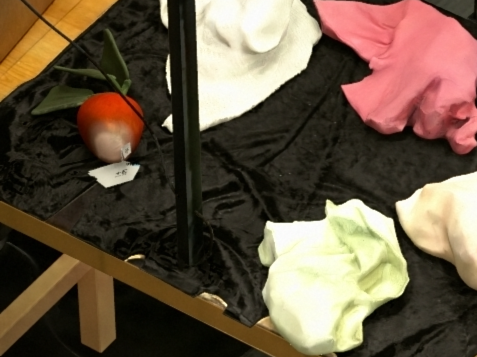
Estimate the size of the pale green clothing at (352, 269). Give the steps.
True span ≈ 16.7 cm
Edges: (264, 299), (401, 254)
Span in the image = sqrt((401 - 264)^2 + (299 - 254)^2) = 144 px
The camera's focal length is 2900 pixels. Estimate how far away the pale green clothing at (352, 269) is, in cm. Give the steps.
Distance from the camera = focal length * true span / span in the image = 2900 * 16.7 / 144 = 336.3 cm
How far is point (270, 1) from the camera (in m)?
3.540
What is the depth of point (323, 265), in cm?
327.6
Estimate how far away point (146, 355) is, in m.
4.461
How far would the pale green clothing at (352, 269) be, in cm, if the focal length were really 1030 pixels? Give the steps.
Distance from the camera = focal length * true span / span in the image = 1030 * 16.7 / 144 = 119.5 cm
